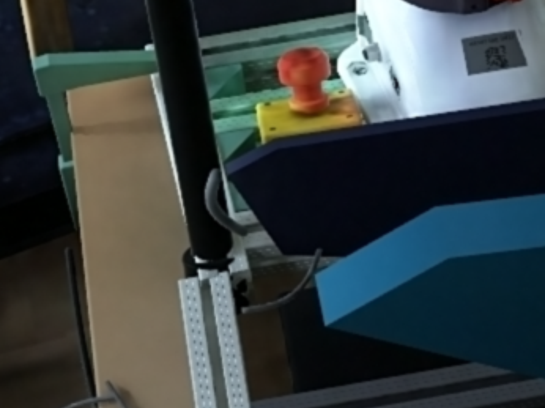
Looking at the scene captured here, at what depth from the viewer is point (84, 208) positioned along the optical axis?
4.781ft

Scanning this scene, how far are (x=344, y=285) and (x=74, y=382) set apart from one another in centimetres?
118.8

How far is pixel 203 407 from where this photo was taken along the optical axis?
127.5 centimetres

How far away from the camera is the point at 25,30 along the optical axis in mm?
2065

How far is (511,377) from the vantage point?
127.6 centimetres

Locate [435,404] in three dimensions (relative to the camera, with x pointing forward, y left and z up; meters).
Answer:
(1.257, -0.109, -0.134)

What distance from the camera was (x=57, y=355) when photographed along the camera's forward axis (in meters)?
2.279

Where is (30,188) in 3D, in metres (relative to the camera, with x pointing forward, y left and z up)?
(2.012, 0.259, 0.017)

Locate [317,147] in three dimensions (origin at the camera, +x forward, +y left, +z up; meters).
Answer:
(1.180, -0.028, 0.036)

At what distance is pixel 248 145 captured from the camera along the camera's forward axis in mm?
1447

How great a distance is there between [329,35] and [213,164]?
0.222m

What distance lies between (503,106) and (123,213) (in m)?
0.378

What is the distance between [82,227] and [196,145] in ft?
0.538

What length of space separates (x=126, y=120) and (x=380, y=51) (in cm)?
23.3

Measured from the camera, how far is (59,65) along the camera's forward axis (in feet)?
4.770

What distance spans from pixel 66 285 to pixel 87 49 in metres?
0.419

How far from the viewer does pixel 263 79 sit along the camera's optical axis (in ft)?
4.967

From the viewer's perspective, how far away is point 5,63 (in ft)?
6.669
